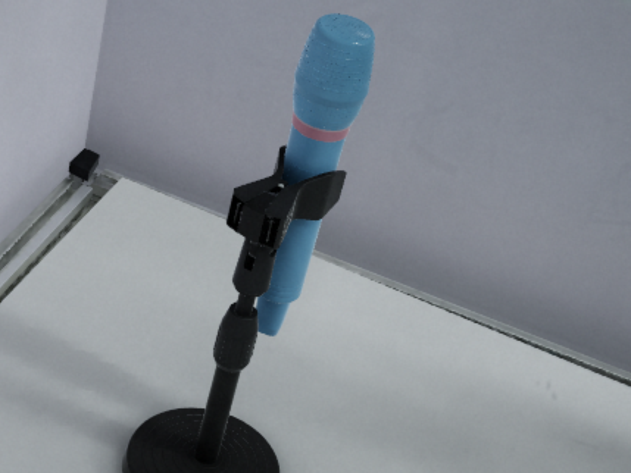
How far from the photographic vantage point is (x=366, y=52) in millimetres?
871

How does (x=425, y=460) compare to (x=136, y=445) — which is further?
(x=425, y=460)

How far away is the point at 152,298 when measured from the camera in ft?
3.881

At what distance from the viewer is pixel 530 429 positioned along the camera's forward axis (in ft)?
3.810

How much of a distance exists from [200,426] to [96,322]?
0.173 metres

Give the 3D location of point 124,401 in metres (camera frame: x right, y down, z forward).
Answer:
(-0.140, 0.121, 1.081)

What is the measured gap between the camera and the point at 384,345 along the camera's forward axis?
1203 mm

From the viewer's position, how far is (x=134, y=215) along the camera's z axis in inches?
49.91

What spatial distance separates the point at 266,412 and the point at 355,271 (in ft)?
0.758

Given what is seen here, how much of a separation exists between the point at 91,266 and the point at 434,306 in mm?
292

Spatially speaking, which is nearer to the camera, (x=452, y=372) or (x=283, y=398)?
(x=283, y=398)

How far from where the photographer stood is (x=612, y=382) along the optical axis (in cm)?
123.4

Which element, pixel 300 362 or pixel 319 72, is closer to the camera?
pixel 319 72

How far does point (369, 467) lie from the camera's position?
108.5 cm

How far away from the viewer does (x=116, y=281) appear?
3.906ft

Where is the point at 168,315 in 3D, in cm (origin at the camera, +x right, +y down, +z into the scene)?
(-11.6, 6.2, 117.1)

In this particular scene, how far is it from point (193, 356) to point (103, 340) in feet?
0.229

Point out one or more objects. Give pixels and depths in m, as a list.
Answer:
- blue microphone [333,100]: 0.878 m
